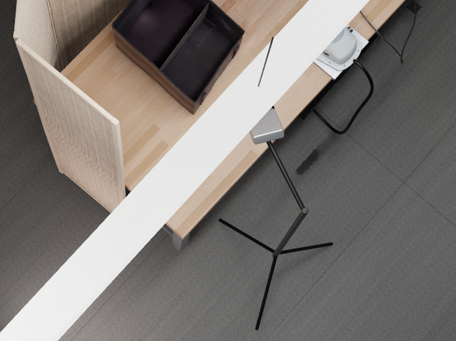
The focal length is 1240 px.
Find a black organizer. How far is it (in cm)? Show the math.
Pixel: (181, 43)
Endpoints: (146, 73), (211, 0)
Span in the image = sqrt((211 - 146)^2 + (73 - 0)^2) = 98 px
Real span: about 36.8 cm
Depth = focal length * real span / span in the image = 1240 * 36.8 / 98 = 465.6 cm
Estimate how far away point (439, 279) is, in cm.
524.9
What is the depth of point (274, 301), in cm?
522.8
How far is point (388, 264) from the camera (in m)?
5.267
